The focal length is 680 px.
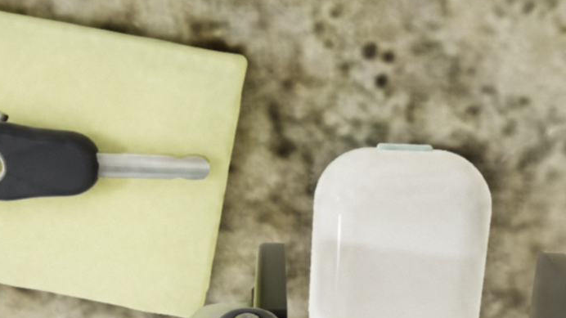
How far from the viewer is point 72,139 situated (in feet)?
0.514

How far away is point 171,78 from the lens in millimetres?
158

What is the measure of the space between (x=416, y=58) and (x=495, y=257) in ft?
0.199

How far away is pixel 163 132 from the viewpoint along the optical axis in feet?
0.531

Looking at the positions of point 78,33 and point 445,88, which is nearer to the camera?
point 78,33

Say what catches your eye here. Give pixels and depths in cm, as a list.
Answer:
- keys [16,148]: 15.7 cm
- small white container [406,213]: 16.4 cm

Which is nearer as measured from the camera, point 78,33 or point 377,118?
point 78,33

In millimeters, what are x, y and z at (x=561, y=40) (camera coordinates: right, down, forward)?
(72, -30, 174)

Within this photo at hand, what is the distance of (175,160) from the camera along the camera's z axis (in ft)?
0.525

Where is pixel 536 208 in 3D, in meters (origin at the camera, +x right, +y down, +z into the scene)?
(0.069, 0.013, 0.186)

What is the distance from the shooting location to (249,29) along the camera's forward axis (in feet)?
0.569

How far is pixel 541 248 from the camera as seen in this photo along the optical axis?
0.189 meters

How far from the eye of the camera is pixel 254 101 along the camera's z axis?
17.9cm

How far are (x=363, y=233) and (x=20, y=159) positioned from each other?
0.273 feet

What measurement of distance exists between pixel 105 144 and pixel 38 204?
2.4cm

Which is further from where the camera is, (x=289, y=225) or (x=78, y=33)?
(x=289, y=225)

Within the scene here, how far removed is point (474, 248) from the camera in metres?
0.167

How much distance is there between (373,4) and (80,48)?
73mm
